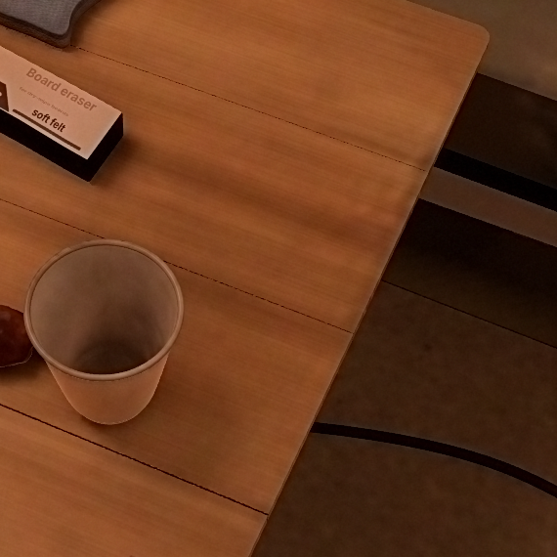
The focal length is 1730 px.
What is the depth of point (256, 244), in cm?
130.0
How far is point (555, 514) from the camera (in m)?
1.68
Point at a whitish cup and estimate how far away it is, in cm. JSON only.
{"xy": [136, 313], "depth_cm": 121.1}
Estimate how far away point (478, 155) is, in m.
1.55
